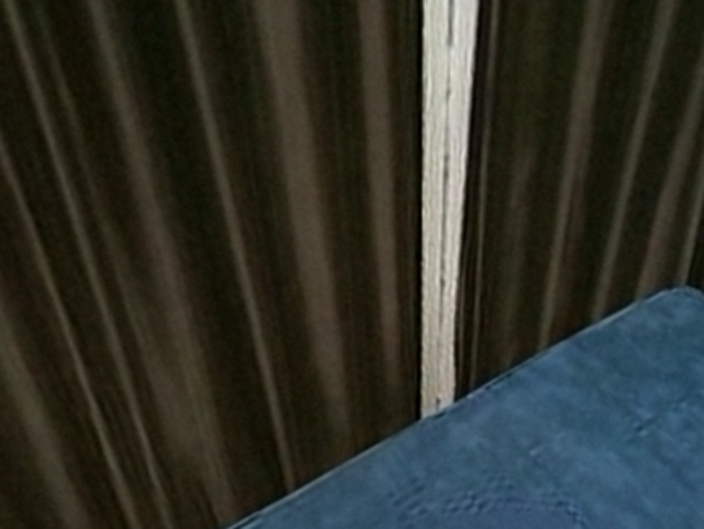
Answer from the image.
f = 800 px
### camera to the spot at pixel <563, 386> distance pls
473 millimeters

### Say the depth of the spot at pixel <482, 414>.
460 millimeters

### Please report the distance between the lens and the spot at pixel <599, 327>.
512 millimeters

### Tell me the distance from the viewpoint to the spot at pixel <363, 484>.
426 millimeters

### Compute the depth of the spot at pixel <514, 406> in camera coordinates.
463 millimeters

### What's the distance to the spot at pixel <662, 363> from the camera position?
482 millimeters

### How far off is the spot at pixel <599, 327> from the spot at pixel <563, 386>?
61 millimeters

